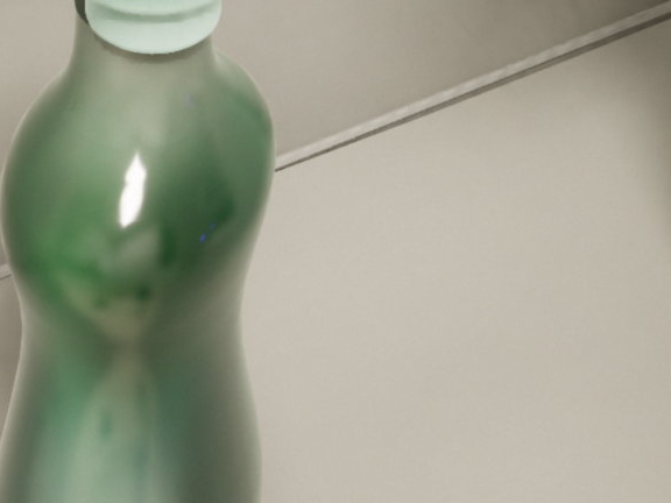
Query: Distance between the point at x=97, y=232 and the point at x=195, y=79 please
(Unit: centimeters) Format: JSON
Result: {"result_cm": 3}
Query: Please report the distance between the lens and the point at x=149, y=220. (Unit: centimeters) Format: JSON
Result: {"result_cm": 40}
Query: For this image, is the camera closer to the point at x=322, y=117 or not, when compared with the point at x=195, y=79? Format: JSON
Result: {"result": false}
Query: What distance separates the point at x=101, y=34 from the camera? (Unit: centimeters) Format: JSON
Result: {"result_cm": 39}
